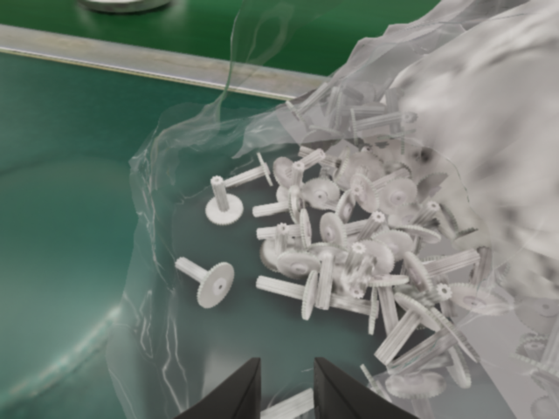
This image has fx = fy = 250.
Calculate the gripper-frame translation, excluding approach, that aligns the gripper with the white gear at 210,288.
left 3.2 centimetres, then up 1.3 centimetres
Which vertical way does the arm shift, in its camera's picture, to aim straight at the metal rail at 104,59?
up
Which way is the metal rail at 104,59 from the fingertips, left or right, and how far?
left 15.6 centimetres
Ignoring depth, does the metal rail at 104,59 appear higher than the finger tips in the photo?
yes
